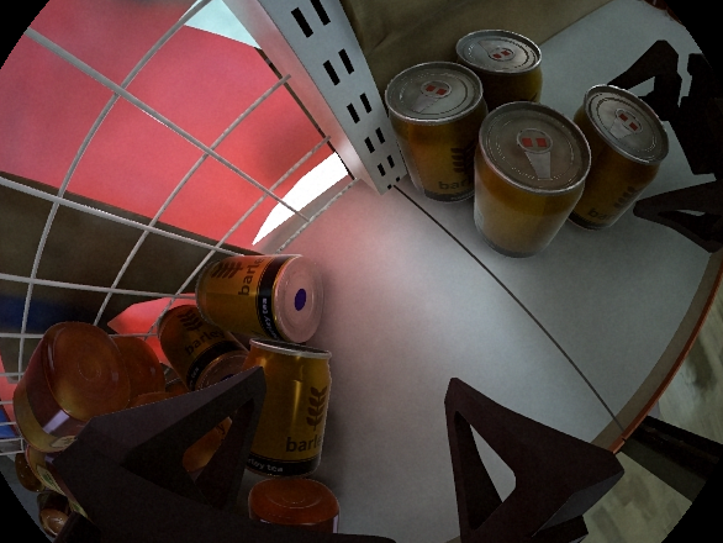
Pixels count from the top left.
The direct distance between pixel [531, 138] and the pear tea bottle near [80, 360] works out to 29 cm.
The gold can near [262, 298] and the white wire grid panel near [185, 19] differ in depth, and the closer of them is the white wire grid panel.
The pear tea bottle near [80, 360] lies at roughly 10 cm from the camera.
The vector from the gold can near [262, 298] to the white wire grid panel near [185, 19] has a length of 16 cm.
